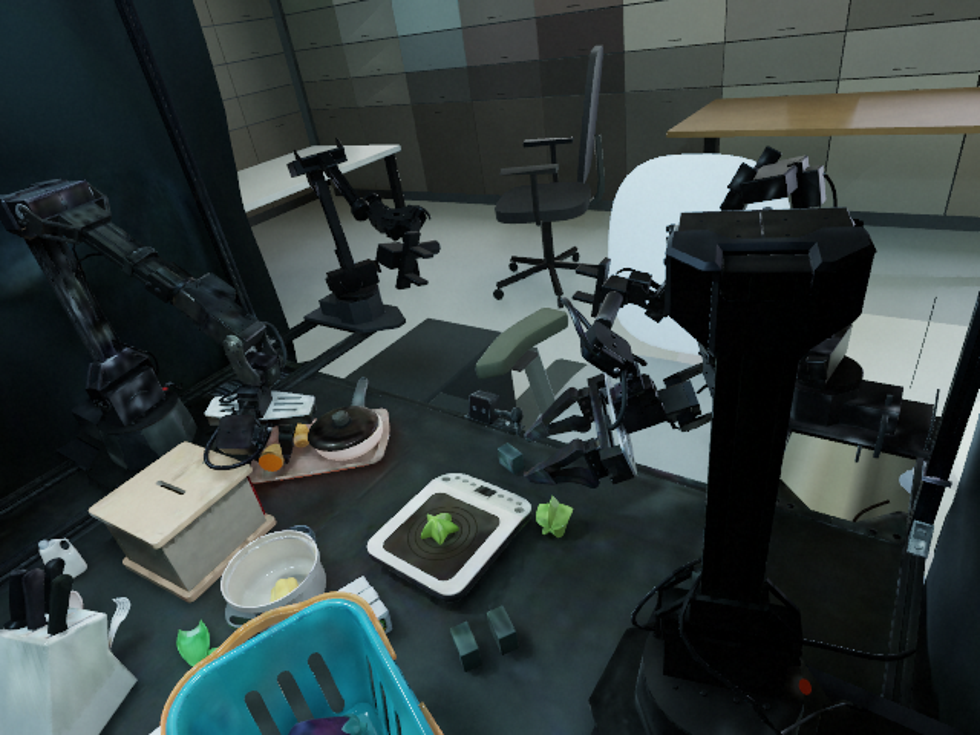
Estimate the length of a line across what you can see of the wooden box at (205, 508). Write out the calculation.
Actual span ≈ 21.2 cm
Endpoints: (124, 566), (249, 478)
Span in pixels = √((249 − 124)² + (566 − 478)²) = 153 px
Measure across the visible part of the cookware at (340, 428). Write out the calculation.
Actual span ≈ 11.5 cm
Endpoints: (308, 440), (378, 416)
Span in pixels = √((378 − 308)² + (440 − 416)²) = 74 px
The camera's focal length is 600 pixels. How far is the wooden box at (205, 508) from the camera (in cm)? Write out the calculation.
Distance = focal length × actual span / span in pixels = 600 × 21.2 / 153 = 83.1 cm
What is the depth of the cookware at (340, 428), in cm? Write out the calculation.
Distance = focal length × actual span / span in pixels = 600 × 11.5 / 74 = 93.2 cm
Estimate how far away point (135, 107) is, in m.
1.040
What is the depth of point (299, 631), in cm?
56.5
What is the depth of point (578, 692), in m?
0.597
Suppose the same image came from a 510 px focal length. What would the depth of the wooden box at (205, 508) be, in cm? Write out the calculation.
Distance = focal length × actual span / span in pixels = 510 × 21.2 / 153 = 70.7 cm
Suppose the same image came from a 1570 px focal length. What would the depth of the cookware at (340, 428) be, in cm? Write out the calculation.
Distance = focal length × actual span / span in pixels = 1570 × 11.5 / 74 = 244.0 cm
